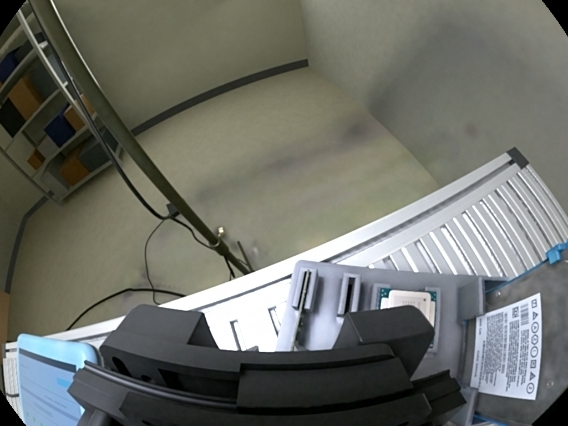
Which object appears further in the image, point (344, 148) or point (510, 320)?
point (344, 148)

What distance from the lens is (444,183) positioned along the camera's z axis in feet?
3.354

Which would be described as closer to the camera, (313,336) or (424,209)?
(313,336)

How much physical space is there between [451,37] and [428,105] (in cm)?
38.9

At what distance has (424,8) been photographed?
0.568 m

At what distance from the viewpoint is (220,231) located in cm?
48.3

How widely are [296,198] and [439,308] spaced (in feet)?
3.423

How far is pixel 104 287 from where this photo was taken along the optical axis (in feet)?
3.558

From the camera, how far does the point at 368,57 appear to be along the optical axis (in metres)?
1.142

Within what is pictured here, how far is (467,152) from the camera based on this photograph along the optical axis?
2.574ft

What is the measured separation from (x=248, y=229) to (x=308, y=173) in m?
0.453

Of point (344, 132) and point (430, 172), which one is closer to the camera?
point (430, 172)

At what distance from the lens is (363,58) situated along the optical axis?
119.4cm

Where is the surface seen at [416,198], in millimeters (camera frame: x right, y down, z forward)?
(686, -76, 1059)

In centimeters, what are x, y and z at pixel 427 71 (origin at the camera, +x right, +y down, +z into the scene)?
(67.0, -66.0, 78.8)

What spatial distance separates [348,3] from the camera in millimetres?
973

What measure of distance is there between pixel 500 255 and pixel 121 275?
157.6cm
